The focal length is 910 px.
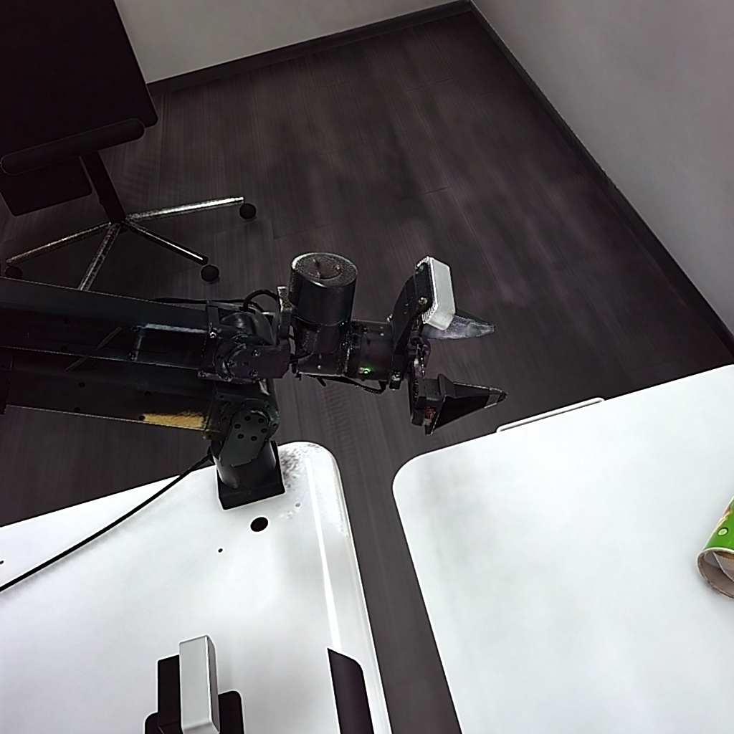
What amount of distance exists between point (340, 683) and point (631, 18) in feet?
5.988

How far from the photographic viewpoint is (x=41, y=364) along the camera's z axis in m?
0.825

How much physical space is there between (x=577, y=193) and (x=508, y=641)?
200.5 cm

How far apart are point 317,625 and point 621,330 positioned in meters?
1.527

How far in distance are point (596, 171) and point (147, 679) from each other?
7.357ft

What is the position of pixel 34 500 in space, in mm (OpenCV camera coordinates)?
(-782, 315, 2148)

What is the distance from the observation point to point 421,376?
878mm

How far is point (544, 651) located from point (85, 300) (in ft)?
1.740

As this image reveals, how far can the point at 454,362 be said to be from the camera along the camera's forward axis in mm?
2208

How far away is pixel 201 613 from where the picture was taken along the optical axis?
861 mm

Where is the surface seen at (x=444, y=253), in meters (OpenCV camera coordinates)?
(0.217, -0.320, 2.568)

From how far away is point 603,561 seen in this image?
91.5 centimetres

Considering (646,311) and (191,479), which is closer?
(191,479)

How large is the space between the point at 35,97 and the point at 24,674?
193.2cm

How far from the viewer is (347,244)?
2.708m

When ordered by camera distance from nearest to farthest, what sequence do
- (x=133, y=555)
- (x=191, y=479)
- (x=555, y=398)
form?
(x=133, y=555)
(x=191, y=479)
(x=555, y=398)

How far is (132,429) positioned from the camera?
2.272m

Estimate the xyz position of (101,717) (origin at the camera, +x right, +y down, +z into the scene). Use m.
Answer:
(-0.233, 0.307, 0.800)

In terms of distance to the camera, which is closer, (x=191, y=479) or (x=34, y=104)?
(x=191, y=479)

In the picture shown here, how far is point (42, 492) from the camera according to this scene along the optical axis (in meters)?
2.163

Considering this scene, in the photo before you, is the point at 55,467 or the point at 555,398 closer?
the point at 555,398

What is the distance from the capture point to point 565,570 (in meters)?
0.916

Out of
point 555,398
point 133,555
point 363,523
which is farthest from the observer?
point 555,398
